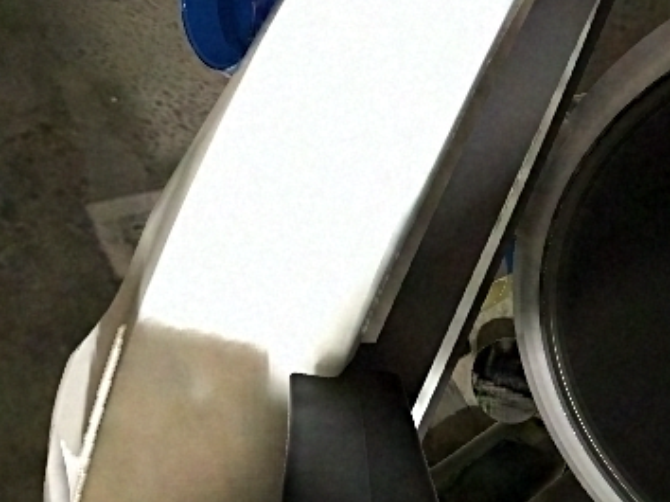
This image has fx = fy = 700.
Q: Along the viewing direction, how far away is the spot at pixel (19,99), in cm?
A: about 56.8cm
Q: Which one is less deep in the scene, the spot at pixel (644,497) or the spot at pixel (243,84)?
A: the spot at pixel (243,84)
Q: Roughly how far is the spot at pixel (307,239) from the spot at pixel (19,99) in the actual scene, in cm?
A: about 57.2cm
Q: Give me the depth of the spot at pixel (307,239). [cm]
A: about 7.3cm
Q: Estimate the distance that separates the spot at pixel (394,165) and the spot at pixel (108,404). [cm]
A: about 4.4cm
